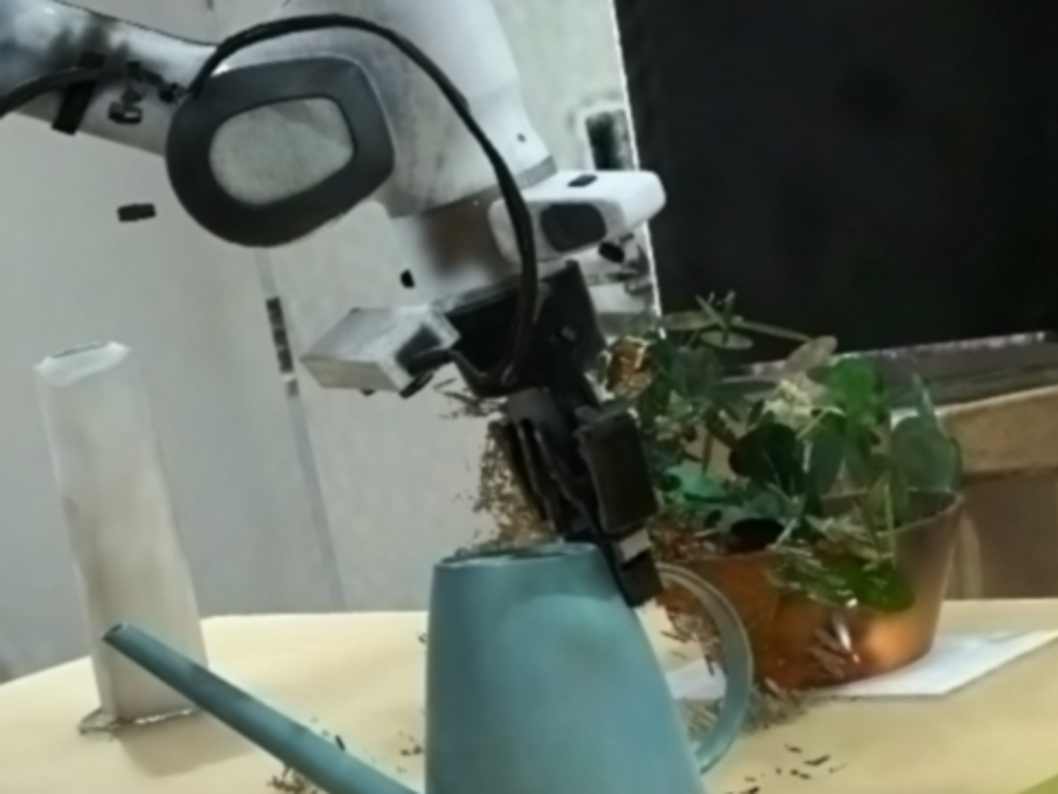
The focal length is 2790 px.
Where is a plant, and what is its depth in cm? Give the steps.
Position in the image: (883, 545)
Edge pixels: (724, 307), (879, 676)
Size in the image = sqrt((879 - 724)^2 + (676 - 307)^2) = 400 px
Physical size ≈ 25.5 cm
Depth = focal length * physical size / size in the image = 2790 * 25.5 / 400 = 177.9 cm
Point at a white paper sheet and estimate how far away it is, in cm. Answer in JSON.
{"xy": [944, 669], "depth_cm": 175.6}
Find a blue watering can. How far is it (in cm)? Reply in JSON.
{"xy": [525, 651], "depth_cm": 138.5}
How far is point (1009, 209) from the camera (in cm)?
319.2
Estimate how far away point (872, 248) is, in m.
3.34
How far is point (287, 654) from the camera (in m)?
2.34
